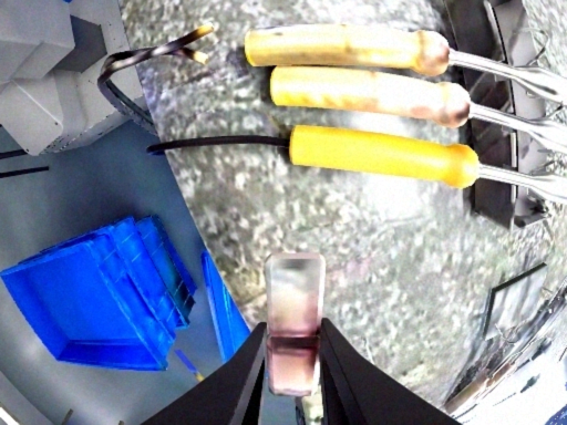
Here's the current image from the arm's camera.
How far is the dark cords at <106, 73> from where the picture was taken? In cm, please. Round it. Digits only.

13

Roughly how far is the black cord at <237, 138> from the dark cords at <106, 73> in the actual scene? In cm, please. Round it. Digits only.

10

From the camera, how far is the black cord at <237, 138>? In cm, please. Round it. Digits only.

18

